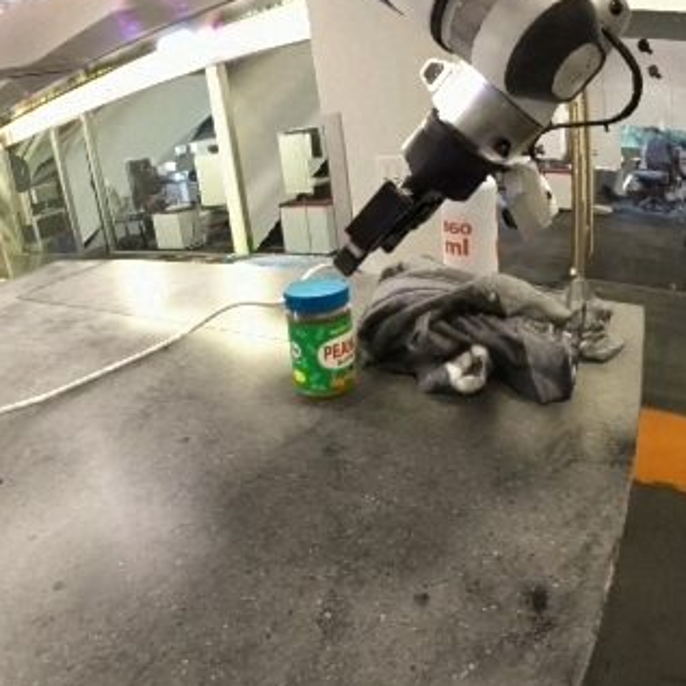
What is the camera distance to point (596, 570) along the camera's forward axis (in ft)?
1.08

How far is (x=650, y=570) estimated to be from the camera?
1368 millimetres

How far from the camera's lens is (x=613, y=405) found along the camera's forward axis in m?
0.53

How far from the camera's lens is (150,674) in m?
0.27

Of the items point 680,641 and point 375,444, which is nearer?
point 375,444

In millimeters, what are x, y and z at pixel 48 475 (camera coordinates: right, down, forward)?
(-310, 140, 478)

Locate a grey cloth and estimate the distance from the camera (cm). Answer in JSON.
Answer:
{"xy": [449, 304], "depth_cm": 57.1}

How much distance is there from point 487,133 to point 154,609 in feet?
1.43

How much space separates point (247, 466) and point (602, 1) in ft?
1.62

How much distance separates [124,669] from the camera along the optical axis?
27.1 centimetres

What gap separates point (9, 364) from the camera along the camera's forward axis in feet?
2.57

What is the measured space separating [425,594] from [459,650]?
2.09 inches

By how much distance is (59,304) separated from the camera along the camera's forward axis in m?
1.12

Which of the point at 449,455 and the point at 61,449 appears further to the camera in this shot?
the point at 61,449

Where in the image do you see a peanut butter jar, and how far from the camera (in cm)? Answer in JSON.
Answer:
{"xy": [330, 332], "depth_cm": 55.5}

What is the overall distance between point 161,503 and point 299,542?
0.461 feet

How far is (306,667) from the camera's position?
11.01 inches

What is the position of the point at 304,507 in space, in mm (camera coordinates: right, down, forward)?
(-31, 139, 426)

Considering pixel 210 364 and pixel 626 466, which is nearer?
pixel 626 466
